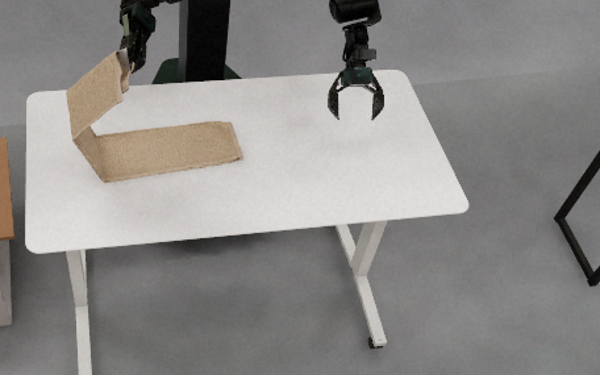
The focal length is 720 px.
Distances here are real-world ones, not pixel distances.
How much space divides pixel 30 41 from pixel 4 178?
51.18 inches

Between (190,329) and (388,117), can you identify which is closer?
(388,117)

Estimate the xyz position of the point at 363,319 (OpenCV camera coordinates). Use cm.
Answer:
(23.1, 48.3, 268.8)

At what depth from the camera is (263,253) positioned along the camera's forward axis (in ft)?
9.223

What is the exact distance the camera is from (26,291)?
2541mm

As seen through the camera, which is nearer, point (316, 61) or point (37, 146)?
point (37, 146)

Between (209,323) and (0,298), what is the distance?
73.0cm

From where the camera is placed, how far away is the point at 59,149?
197.1 cm

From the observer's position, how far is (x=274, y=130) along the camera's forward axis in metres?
2.138

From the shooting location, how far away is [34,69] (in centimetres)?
329.8

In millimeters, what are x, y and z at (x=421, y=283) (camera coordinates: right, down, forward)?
(462, 368, 2832)

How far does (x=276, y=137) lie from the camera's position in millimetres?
2121

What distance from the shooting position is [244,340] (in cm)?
255.4

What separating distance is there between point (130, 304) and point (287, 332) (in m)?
0.575

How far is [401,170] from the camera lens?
2104 mm

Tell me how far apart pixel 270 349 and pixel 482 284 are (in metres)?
0.885

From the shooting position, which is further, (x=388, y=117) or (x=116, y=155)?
(x=388, y=117)
